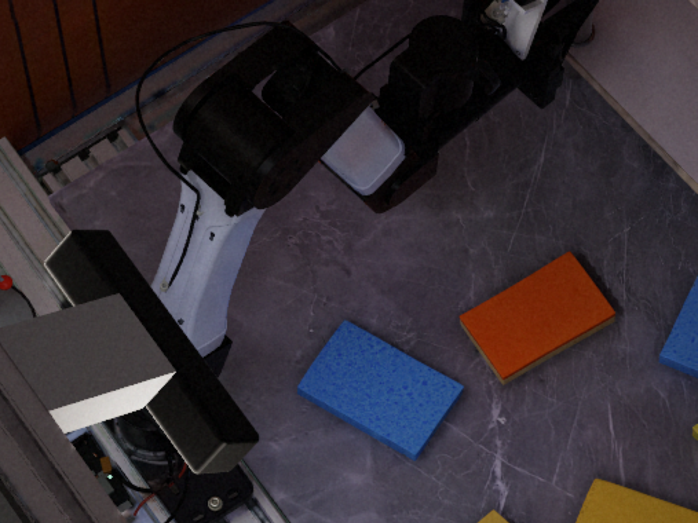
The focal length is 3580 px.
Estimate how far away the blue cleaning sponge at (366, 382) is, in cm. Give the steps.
Real size ≈ 12.2 cm
Endpoints: (318, 354), (440, 424)
Size in the image = √((440 − 318)² + (424 − 354)²) = 141 px
Depth = focal length × real size / size in the image = 3580 × 12.2 / 141 = 309.8 cm
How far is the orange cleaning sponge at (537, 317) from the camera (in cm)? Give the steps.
Real size ≈ 11.5 cm
Endpoints: (480, 352), (594, 284)
Size in the image = √((594 − 480)² + (352 − 284)²) = 133 px
Depth = focal length × real size / size in the image = 3580 × 11.5 / 133 = 309.5 cm
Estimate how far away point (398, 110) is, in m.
2.921
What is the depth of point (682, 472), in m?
2.993
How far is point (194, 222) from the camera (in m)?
2.753
